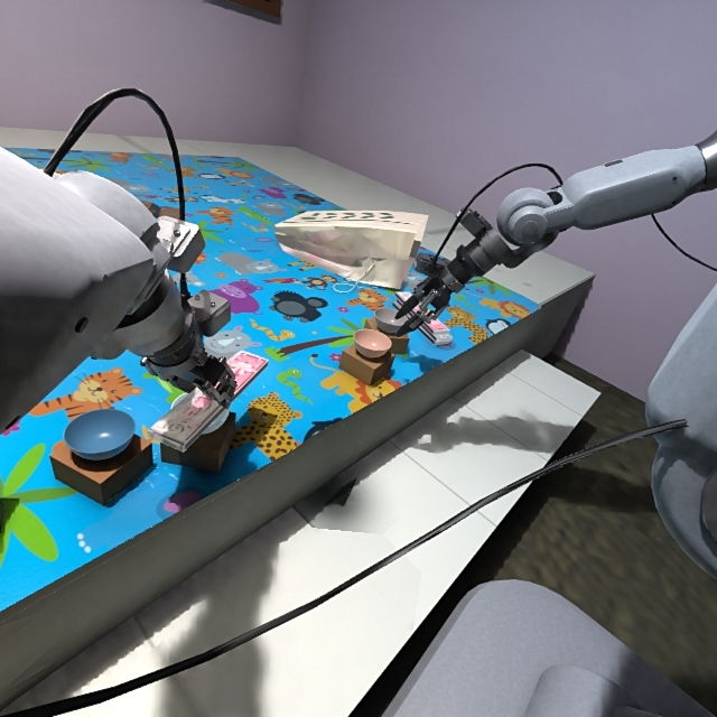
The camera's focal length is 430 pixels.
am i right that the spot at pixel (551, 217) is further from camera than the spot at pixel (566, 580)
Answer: No.
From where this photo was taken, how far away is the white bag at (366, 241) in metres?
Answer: Approximately 1.296 m.
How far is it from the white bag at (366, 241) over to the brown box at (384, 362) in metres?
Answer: Approximately 0.558 m.
